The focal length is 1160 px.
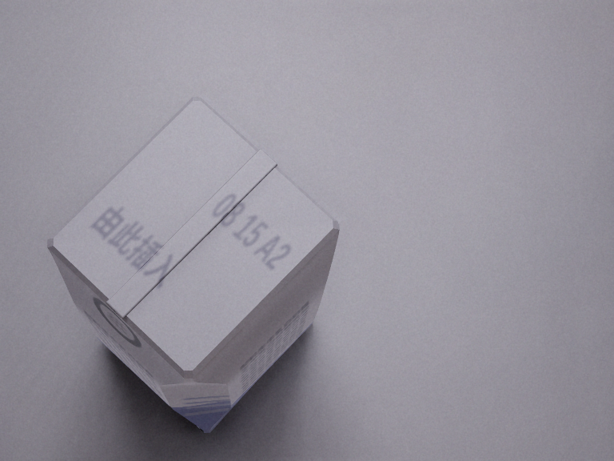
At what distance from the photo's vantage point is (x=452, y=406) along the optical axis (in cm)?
33.2

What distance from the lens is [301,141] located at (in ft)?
1.158

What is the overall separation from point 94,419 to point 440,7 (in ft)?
0.542

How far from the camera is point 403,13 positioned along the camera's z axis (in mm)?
366

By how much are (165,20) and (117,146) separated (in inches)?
1.74

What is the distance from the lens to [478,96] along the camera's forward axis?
35.9cm

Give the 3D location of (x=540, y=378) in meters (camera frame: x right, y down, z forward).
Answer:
(0.068, 0.043, 0.335)

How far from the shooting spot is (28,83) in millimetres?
354

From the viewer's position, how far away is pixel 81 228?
0.240 metres

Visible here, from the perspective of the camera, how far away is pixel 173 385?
260 mm

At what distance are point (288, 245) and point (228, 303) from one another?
1.8cm

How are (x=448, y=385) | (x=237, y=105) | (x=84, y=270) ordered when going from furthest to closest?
(x=237, y=105)
(x=448, y=385)
(x=84, y=270)

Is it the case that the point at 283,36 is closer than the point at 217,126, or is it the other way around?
the point at 217,126

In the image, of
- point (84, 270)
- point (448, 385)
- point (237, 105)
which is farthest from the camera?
point (237, 105)

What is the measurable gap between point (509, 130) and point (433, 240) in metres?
0.043

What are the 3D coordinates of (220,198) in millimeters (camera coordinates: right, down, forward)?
(-18, -7, 243)

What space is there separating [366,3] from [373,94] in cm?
3.1

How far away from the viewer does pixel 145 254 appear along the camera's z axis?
239mm

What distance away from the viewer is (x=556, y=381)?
0.335 metres

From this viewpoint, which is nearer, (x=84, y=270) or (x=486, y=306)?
(x=84, y=270)

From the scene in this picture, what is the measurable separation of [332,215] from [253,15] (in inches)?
5.40

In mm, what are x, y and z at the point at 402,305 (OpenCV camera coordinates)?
(28, 22, 340)
